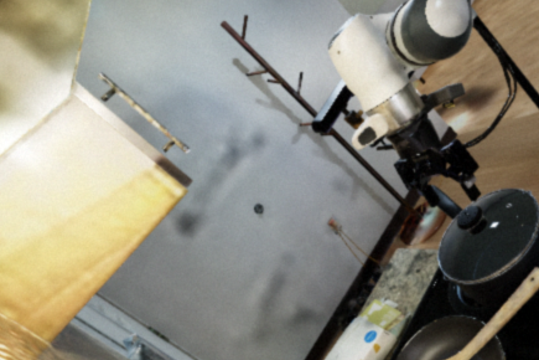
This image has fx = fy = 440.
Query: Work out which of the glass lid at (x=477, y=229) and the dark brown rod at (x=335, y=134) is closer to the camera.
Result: the glass lid
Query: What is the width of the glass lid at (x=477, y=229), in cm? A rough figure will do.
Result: 13 cm
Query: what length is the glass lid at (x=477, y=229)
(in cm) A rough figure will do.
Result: 20 cm
